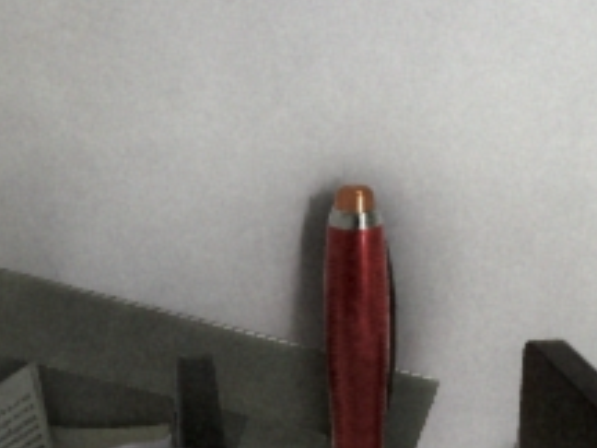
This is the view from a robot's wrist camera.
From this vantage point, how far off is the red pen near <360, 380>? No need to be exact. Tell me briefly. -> Roughly 20 cm.
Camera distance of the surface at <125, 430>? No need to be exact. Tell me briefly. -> Looks like 40 cm.
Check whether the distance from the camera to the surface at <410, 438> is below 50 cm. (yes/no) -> yes
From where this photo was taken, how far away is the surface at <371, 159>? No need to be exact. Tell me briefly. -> 20 cm.
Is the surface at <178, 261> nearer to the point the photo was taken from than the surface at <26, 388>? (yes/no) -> yes
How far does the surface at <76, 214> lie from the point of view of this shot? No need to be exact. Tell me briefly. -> Depth: 19 cm.
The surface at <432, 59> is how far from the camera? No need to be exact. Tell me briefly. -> Maybe 19 cm.
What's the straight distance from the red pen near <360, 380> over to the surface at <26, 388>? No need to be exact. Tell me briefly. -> It comes to 23 cm.
